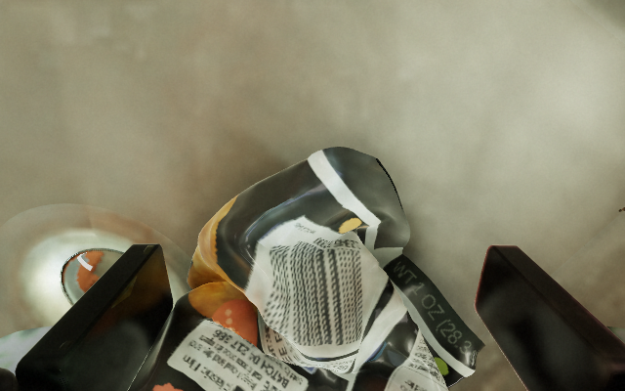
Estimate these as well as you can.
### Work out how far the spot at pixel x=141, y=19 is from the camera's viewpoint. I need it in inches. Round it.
3

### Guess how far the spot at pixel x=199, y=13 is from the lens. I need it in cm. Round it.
8

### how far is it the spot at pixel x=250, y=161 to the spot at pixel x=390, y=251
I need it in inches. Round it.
2

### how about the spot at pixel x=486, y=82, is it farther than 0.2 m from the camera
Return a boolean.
False

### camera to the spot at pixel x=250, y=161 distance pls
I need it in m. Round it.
0.10

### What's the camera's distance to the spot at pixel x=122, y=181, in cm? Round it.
11

